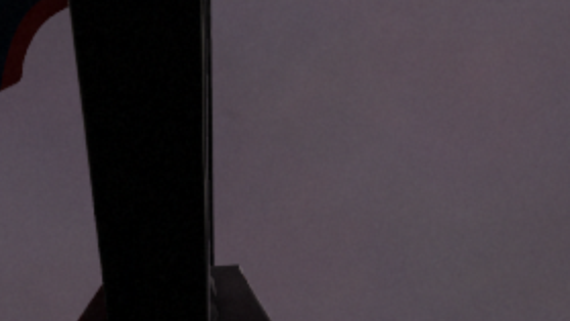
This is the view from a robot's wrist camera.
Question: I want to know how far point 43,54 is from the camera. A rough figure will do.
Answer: 103 cm.

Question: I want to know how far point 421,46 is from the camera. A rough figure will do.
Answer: 102 cm.

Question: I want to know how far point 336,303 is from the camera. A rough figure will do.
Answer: 98 cm.

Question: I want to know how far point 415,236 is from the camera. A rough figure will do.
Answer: 99 cm.

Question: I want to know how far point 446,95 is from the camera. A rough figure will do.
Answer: 102 cm.

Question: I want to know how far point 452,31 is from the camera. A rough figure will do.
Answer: 103 cm.

